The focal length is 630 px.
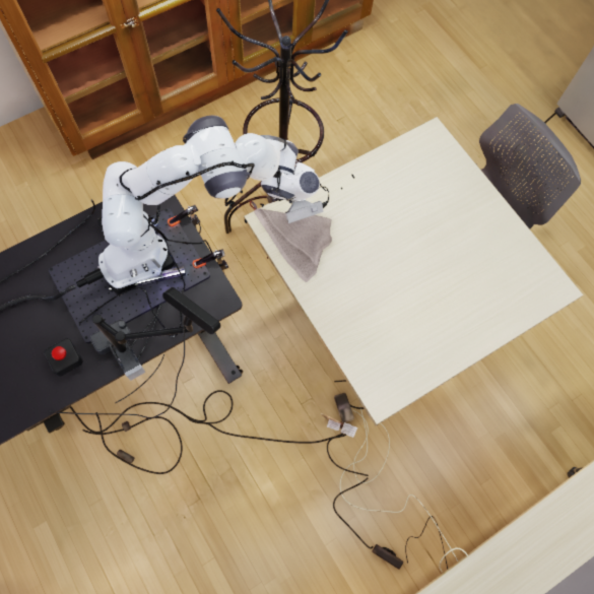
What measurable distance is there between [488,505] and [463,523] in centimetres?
13.6

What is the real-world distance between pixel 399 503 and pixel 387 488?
0.247ft

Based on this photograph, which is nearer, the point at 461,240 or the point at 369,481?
the point at 461,240

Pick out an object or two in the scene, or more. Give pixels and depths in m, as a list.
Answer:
- gray chair (521, 208): 2.651 m
- greyish cloth towel (299, 253): 2.314 m
- dark coat rack (284, 71): 2.193 m

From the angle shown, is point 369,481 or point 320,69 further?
point 320,69

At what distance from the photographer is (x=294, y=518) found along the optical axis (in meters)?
2.655

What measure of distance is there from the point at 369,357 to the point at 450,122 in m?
1.770

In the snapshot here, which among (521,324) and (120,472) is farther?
(120,472)

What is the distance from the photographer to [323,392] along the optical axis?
284.9cm

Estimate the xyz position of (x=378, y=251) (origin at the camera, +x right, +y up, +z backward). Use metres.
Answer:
(0.300, 0.169, -2.330)

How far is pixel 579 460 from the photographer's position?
2.767 metres

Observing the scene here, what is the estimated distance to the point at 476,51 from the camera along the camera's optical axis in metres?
3.571

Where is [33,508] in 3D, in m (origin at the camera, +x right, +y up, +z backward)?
(-1.104, -0.883, -2.646)

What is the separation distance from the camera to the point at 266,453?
9.014ft

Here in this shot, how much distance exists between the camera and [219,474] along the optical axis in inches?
106.74

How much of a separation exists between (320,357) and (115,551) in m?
1.185

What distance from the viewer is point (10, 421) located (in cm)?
193.8

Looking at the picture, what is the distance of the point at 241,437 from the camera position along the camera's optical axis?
9.079ft
